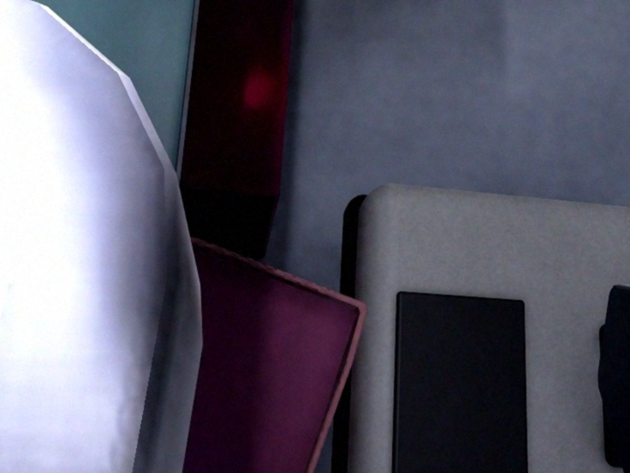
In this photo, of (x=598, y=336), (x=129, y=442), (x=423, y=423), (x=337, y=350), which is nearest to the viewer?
(x=129, y=442)

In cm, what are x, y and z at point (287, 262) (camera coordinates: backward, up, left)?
(-96.1, -3.6, 3.8)

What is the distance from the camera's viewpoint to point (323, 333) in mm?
661

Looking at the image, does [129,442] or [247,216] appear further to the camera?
[247,216]

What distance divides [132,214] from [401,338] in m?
0.710

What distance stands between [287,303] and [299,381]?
0.244 feet

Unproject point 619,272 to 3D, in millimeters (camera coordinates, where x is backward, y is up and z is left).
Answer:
(-801, -42, -363)

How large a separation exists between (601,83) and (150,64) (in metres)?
1.049

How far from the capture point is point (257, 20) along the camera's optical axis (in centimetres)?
72.1

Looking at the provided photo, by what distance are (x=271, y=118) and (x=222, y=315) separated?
0.201 metres

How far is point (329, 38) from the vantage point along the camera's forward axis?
1.053m

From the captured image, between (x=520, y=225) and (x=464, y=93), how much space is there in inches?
13.09

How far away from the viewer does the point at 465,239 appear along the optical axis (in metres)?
0.788

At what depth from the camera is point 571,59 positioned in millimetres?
1099

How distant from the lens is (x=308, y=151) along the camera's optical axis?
1005 mm

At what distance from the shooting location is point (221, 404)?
0.634m

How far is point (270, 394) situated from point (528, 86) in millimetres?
695

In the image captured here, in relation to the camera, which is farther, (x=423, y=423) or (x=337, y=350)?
(x=423, y=423)

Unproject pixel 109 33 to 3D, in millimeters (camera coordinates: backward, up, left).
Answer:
(-203, 58, 59)

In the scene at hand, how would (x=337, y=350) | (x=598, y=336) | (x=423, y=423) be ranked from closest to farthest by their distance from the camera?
(x=337, y=350) → (x=423, y=423) → (x=598, y=336)

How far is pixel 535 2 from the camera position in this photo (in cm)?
111.6

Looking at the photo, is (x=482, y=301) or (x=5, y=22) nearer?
(x=5, y=22)

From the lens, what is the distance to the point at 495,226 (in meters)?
0.796
